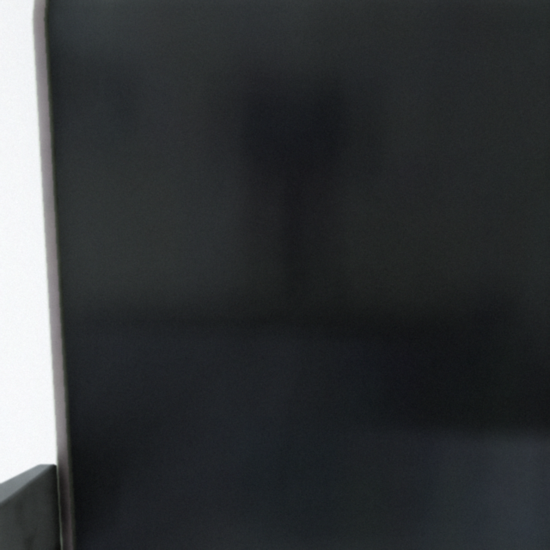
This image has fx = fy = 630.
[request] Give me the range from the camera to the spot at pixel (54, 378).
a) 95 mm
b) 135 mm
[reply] a
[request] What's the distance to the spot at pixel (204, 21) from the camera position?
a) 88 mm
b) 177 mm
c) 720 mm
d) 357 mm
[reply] a
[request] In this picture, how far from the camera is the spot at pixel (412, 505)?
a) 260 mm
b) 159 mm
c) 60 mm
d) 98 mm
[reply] d
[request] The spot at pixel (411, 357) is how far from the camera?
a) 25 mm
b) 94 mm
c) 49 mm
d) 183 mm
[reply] b
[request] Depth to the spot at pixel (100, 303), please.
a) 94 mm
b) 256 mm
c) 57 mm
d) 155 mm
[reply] a
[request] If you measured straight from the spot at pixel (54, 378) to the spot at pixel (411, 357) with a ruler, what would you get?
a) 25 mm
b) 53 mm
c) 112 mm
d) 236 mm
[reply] b
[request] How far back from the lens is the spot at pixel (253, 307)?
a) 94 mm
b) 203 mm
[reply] a
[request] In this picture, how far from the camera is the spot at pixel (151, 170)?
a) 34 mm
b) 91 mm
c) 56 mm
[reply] b
